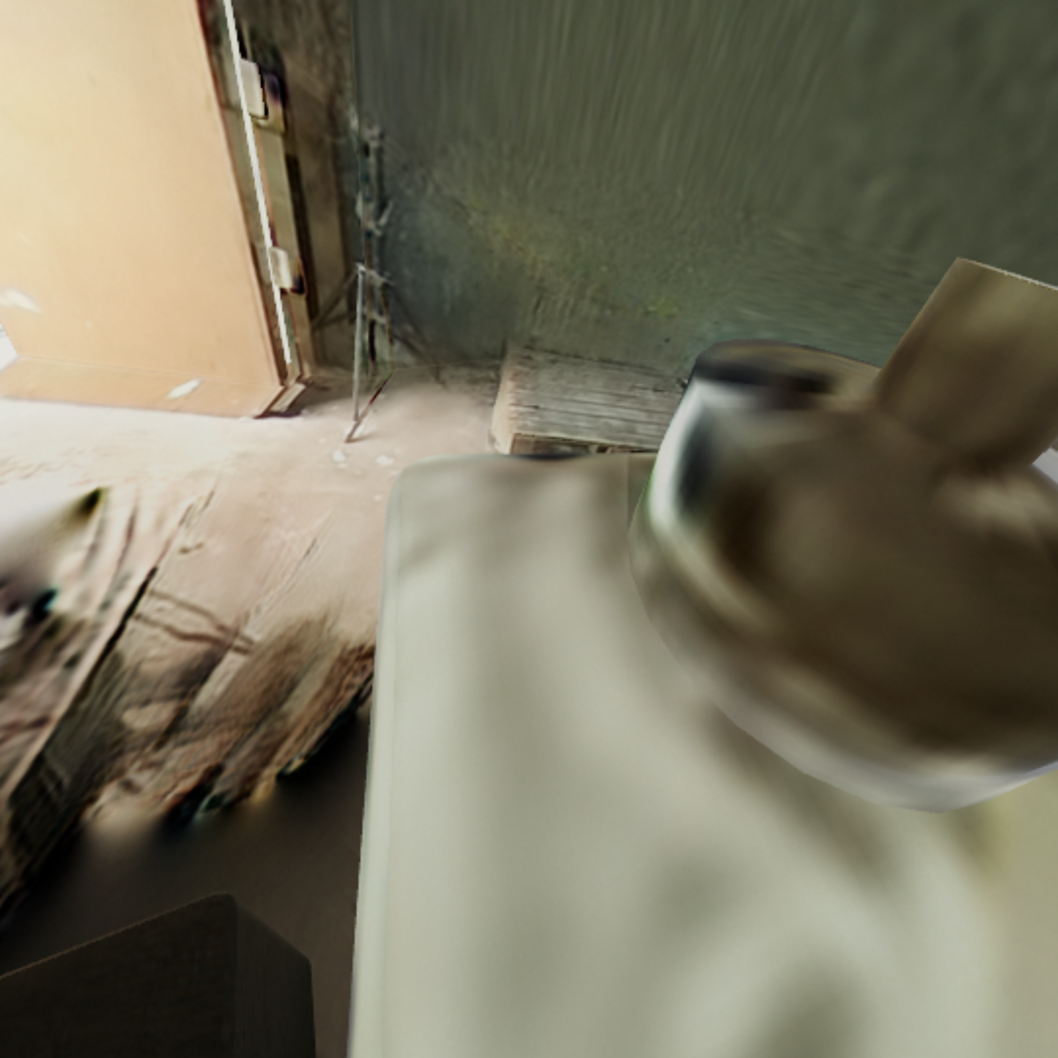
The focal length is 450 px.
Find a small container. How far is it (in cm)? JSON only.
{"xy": [910, 627], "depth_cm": 4.8}
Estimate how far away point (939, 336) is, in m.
0.061
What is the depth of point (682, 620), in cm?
7.2
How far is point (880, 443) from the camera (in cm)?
6.1
